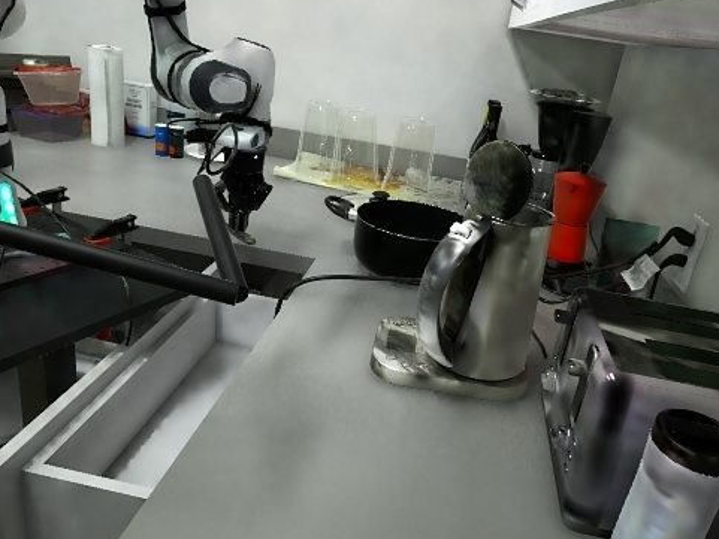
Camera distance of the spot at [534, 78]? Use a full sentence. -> From the lens, the spot at [534, 78] is about 1.73 metres away.
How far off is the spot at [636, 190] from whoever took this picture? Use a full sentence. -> The image puts the spot at [636, 190] at a depth of 1.33 metres.
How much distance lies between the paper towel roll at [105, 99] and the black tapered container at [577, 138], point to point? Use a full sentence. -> Taking depth into account, the paper towel roll at [105, 99] and the black tapered container at [577, 138] are 1.33 metres apart.
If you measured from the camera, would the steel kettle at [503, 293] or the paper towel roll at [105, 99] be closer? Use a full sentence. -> Looking at the steel kettle at [503, 293] and the paper towel roll at [105, 99], what sits nearer the lens is the steel kettle.
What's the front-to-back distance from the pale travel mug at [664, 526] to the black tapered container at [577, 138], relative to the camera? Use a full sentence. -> Compared with the pale travel mug at [664, 526], the black tapered container at [577, 138] is farther from the lens by 1.06 metres.
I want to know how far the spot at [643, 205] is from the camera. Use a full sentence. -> The camera sees the spot at [643, 205] at a depth of 1.26 metres.
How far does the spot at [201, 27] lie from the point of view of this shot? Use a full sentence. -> The camera is separated from the spot at [201, 27] by 1.86 metres.
